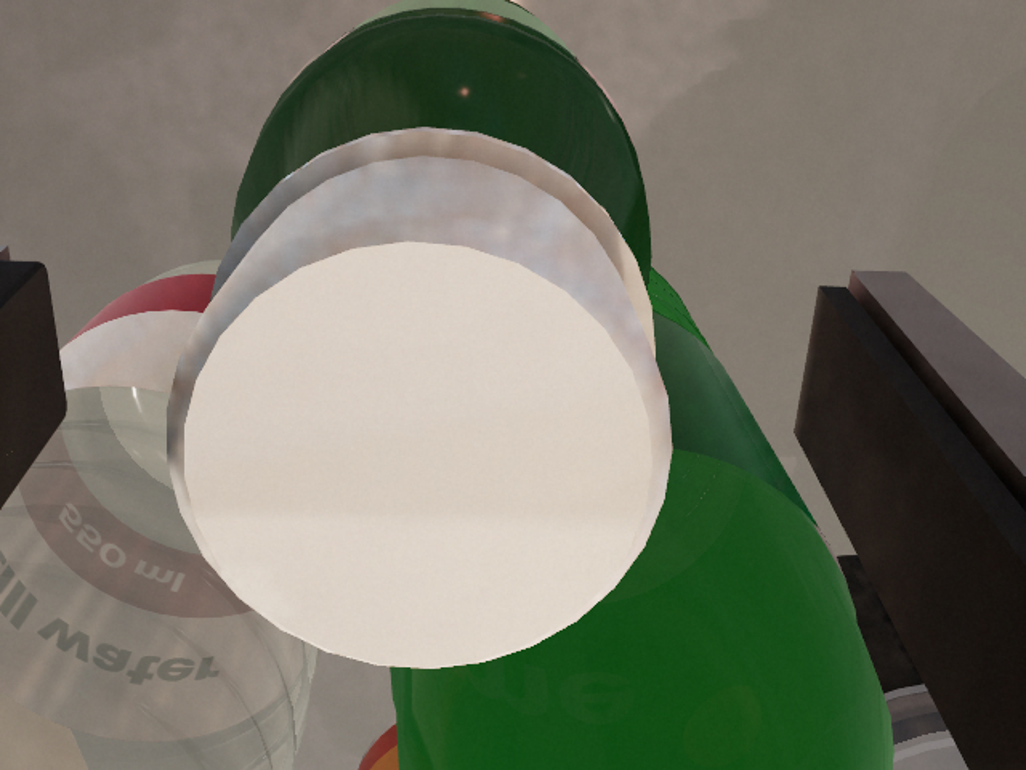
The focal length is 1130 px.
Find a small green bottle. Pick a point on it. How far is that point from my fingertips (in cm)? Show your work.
Where the fingertips would meet: at (434, 347), depth ~ 8.4 cm
Small green bottle: at (456, 174), depth ~ 7.2 cm
Ahead = object depth - fingertip depth = 7.2 - 8.4 = -1.2 cm
Right of the fingertips ~ 0.2 cm
Down from the fingertips ~ -1.1 cm
Distance = sqrt(ahead**2 + right**2 + down**2) = sqrt((-1.2)**2 + 0.2**2 + (-1.1)**2) = 1.6 cm
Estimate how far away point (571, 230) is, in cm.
7.1
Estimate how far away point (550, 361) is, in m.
0.063
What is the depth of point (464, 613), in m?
0.069
